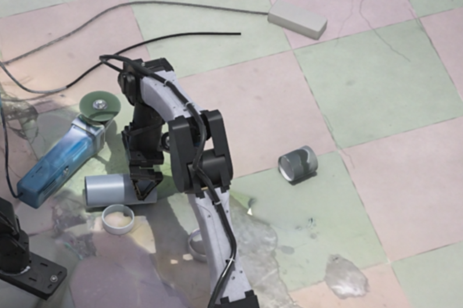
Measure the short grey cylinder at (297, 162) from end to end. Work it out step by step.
Real span ~ 7.8 cm
Opposite edges: (280, 171), (315, 155)
Apparent span = sqrt((315 - 280)**2 + (171 - 155)**2) = 38 px
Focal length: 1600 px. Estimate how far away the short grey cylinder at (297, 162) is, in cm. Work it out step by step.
Distance = focal length * real span / apparent span = 1600 * 7.8 / 38 = 328.4 cm
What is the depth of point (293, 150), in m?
3.130
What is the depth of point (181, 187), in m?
2.709
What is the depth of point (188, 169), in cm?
269.7
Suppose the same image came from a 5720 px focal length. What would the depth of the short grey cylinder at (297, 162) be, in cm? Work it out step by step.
Distance = focal length * real span / apparent span = 5720 * 7.8 / 38 = 1174.1 cm
